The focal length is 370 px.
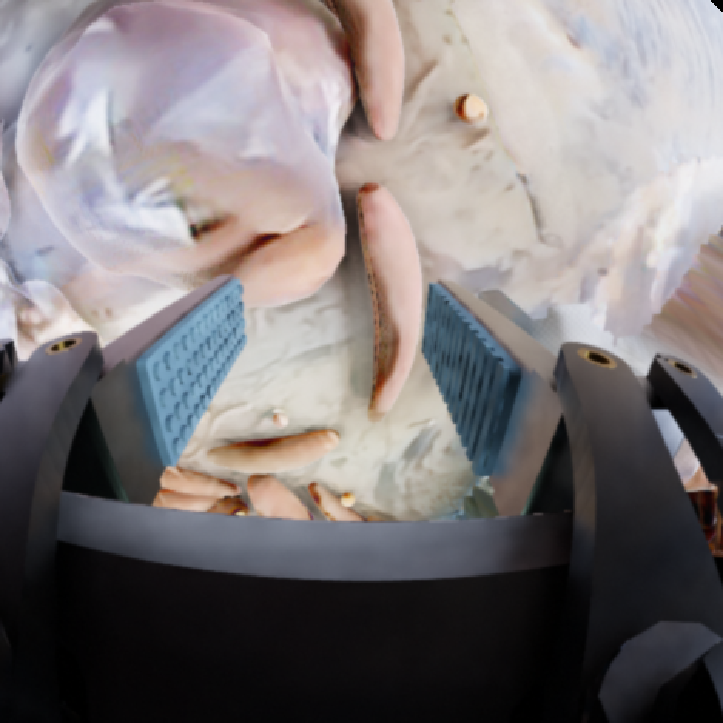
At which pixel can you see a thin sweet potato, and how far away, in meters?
(332, 504), 0.313 meters

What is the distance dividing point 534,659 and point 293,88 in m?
0.179

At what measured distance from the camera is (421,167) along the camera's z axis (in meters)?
0.177

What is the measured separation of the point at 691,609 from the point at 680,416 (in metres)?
0.035

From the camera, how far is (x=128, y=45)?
0.077m

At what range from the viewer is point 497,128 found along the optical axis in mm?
163

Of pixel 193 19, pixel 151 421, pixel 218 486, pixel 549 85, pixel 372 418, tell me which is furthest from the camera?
pixel 218 486

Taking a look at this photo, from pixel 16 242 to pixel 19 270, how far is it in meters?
0.023

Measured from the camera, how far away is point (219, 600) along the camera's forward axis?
1.8 centimetres

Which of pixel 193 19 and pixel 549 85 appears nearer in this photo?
pixel 193 19

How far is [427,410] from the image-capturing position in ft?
0.885

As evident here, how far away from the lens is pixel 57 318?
18.8cm

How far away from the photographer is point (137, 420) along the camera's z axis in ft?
0.169

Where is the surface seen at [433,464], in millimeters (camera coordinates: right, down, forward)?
(62, 86, 304)

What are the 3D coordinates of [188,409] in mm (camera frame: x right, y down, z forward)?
(-35, 9, 69)

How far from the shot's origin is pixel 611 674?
0.009 metres

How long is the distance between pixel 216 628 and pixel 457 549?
17 mm

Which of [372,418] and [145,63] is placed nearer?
[145,63]
